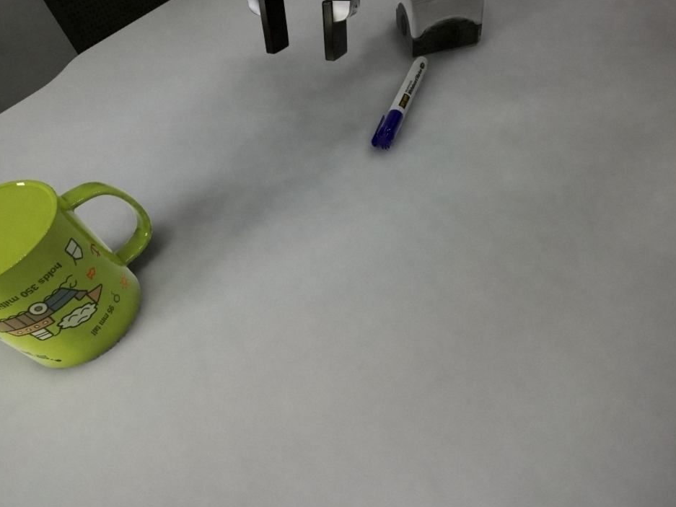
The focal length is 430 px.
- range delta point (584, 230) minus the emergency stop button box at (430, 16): -128 mm
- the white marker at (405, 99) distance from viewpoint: 393 mm
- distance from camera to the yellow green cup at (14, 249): 226 mm
